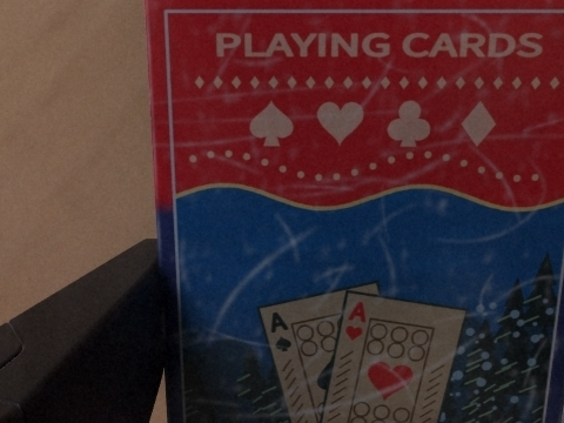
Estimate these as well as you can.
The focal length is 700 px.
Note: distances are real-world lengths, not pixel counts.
[request] Measure how far pixel x=462, y=244 and pixel x=186, y=304 are from each other.
[reply] 1.6 inches
[request] What's the spatial distance between pixel x=351, y=31 and pixel x=262, y=415?
[reply] 2.2 inches
[request] What's the camera depth reading for pixel x=262, y=415?
[reply] 4.1 inches
[request] What distance is there between pixel x=11, y=256 and pixel x=89, y=302?
[reply] 5.7 inches
[request] Tell me the distance from the viewpoint to pixel x=89, y=302.
[reply] 3.3 inches
[request] is pixel x=279, y=15 behind pixel x=11, y=256 depth-wise
(Y/N)
[reply] N
[request] Pixel x=351, y=31: more than 8 inches from the lens or not? (Y/N)
[reply] N
[request] how far away is pixel x=186, y=304 from the camera in this shot
[reply] 3.9 inches
